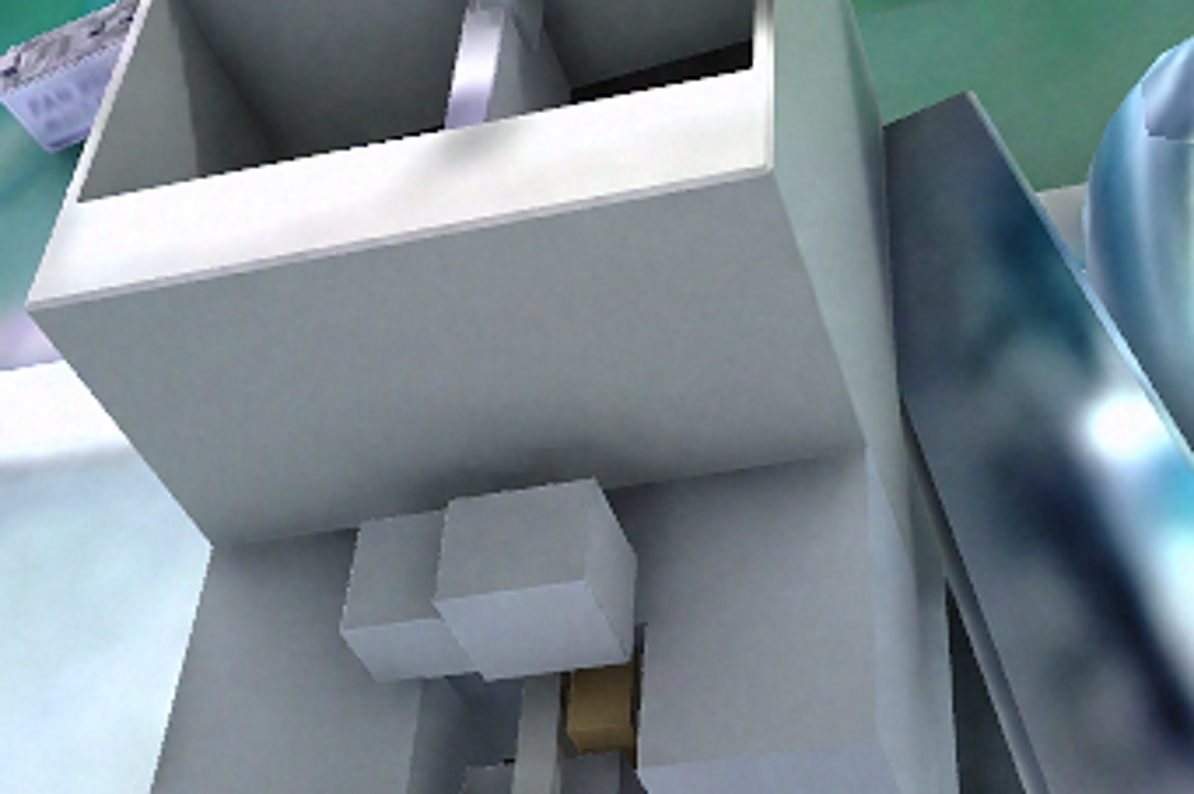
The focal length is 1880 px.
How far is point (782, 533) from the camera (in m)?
0.307
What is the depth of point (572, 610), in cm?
28.8
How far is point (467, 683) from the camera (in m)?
0.316
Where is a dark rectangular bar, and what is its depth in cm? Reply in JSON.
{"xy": [1132, 687], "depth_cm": 30.5}
